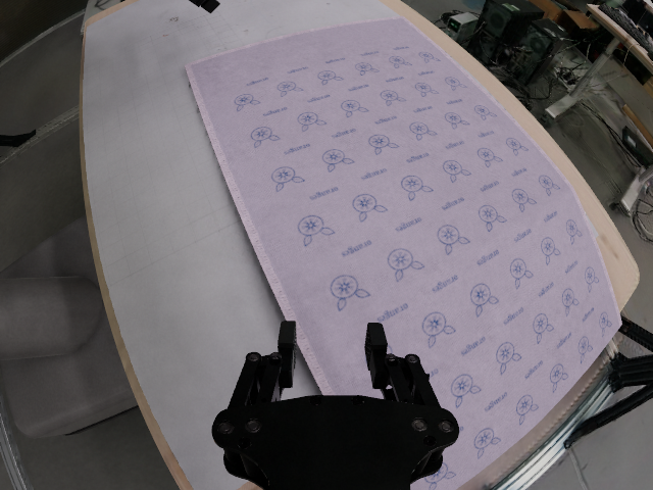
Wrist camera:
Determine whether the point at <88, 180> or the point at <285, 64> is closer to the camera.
The point at <88, 180>.

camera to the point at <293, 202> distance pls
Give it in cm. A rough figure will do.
28 cm.

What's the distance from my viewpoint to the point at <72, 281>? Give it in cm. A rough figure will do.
57 cm.

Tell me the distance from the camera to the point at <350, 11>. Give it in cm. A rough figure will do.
43 cm.

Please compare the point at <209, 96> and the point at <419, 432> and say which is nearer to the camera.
The point at <419, 432>.

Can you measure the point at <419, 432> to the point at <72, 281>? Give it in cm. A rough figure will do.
75 cm.

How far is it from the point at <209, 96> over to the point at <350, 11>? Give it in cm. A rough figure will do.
29 cm.

